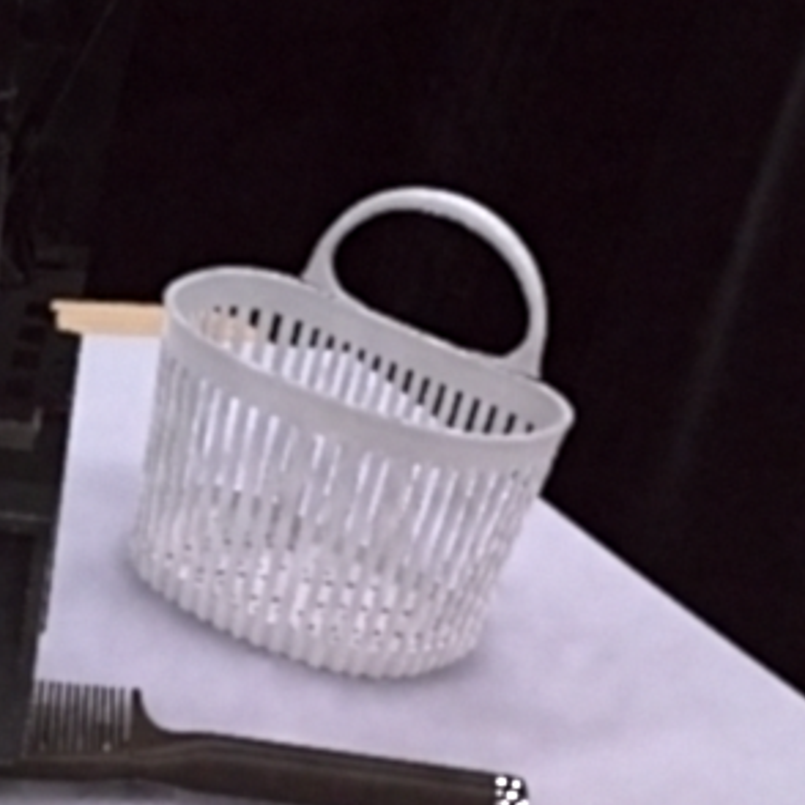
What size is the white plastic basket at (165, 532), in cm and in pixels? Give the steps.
Actual span ≈ 16.6 cm
Opposite edges: (323, 670), (391, 192)
Span in the image = √((391 − 323)² + (670 − 192)²) = 483 px
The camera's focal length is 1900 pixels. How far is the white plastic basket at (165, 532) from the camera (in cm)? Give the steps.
Distance from the camera = focal length × actual span ÷ span in the image = 1900 × 16.6 ÷ 483 = 65.3 cm
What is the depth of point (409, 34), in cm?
187.9
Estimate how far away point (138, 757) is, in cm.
52.2
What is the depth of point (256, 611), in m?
0.64
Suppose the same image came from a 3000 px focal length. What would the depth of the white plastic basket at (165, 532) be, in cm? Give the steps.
Distance from the camera = focal length × actual span ÷ span in the image = 3000 × 16.6 ÷ 483 = 103.1 cm
